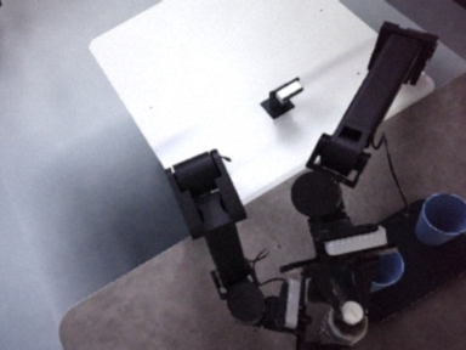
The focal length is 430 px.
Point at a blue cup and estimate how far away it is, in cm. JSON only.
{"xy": [437, 210], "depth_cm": 85.4}
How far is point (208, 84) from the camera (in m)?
1.169
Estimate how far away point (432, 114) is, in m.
1.007
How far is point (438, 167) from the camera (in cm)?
94.6
